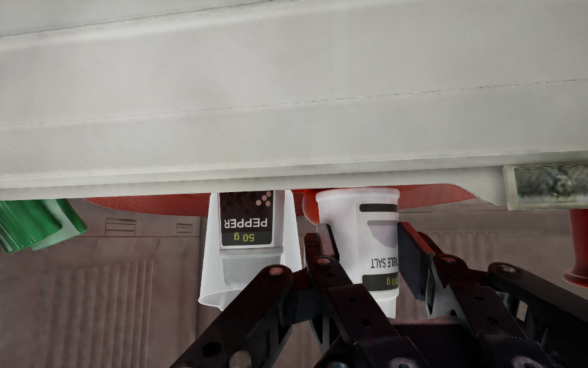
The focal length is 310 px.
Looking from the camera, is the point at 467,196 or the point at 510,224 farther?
the point at 510,224

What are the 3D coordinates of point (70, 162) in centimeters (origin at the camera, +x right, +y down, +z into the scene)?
(-6.0, -0.6, 8.4)

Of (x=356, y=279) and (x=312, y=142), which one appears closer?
(x=312, y=142)

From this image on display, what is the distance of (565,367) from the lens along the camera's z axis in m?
0.094

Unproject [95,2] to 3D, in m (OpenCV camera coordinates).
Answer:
(-0.059, -0.054, 0.093)

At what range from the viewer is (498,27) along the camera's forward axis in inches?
2.86

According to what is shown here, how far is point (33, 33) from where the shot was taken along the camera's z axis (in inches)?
3.73

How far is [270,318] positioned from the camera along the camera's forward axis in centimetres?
9.7

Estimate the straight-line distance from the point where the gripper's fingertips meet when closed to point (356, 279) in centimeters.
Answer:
2.5

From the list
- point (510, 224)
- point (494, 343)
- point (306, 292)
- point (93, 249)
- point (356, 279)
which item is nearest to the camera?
point (494, 343)

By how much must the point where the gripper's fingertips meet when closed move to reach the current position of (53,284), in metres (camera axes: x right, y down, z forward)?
(-0.182, 0.031, 0.026)

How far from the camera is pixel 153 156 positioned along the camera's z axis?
0.081m

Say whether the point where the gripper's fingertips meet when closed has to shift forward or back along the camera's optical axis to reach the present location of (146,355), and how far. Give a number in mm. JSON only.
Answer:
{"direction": "forward", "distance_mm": 113}

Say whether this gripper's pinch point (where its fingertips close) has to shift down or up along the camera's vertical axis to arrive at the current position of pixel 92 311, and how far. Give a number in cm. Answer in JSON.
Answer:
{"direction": "down", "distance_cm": 6.0}

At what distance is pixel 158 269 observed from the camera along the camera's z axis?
0.303 meters

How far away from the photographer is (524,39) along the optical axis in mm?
71

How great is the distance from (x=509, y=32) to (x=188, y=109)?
7.9 cm

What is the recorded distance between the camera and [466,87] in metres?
0.071

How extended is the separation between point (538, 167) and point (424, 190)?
0.175m

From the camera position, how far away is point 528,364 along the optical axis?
0.065m

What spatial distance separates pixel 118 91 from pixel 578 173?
4.66 inches

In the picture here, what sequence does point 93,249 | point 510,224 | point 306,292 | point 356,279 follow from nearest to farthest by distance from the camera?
point 306,292 < point 356,279 < point 93,249 < point 510,224

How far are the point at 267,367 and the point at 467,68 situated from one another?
0.331 ft

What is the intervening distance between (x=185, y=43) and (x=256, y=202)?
98 mm

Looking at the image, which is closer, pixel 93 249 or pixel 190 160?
pixel 190 160

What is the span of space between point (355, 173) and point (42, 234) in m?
0.131

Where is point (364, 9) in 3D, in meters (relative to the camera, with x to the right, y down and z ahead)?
(0.018, -0.044, 0.079)
